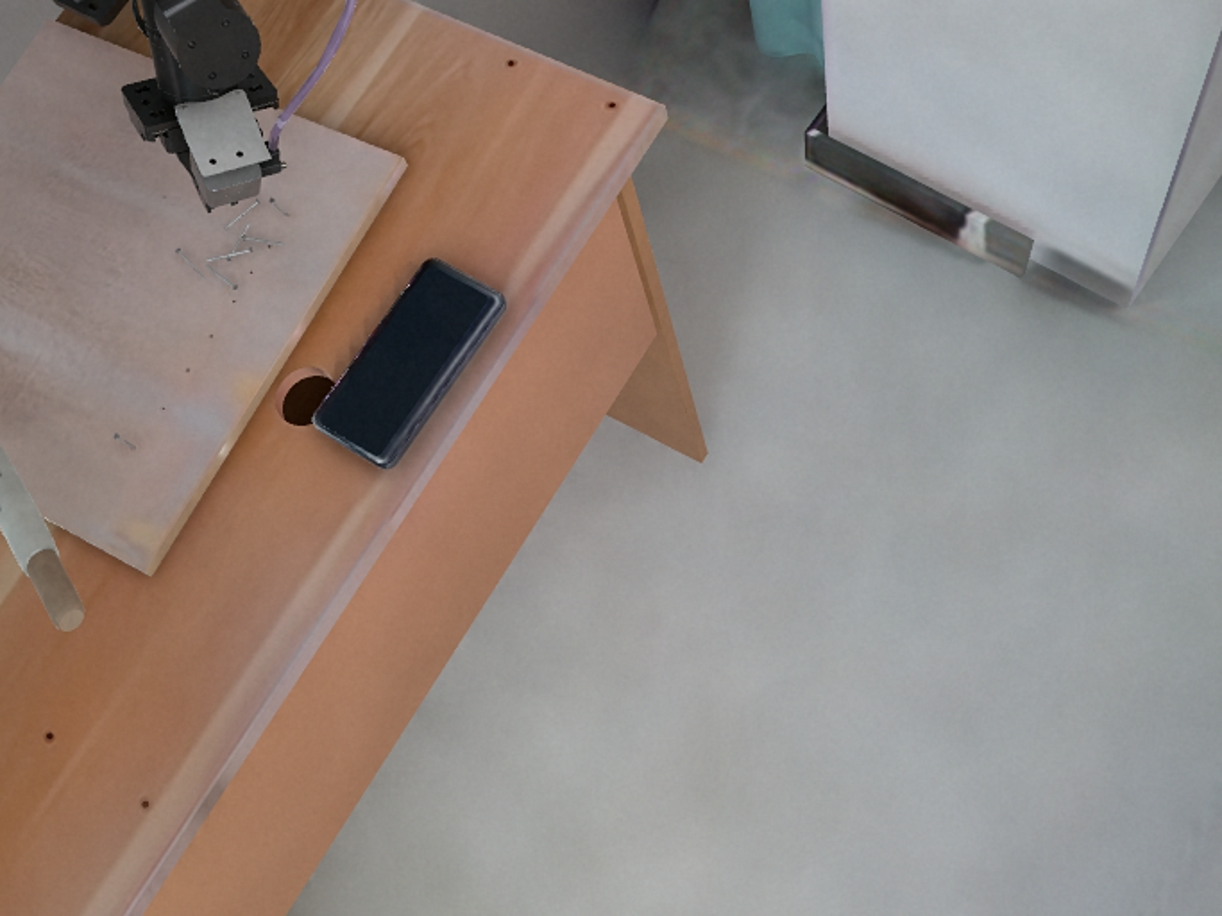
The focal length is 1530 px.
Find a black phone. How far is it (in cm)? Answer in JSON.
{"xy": [424, 340], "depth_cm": 117.2}
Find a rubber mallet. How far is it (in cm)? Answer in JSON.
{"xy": [20, 521], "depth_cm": 98.1}
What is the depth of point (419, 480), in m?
1.153
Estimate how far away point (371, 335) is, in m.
1.183
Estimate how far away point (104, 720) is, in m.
1.138
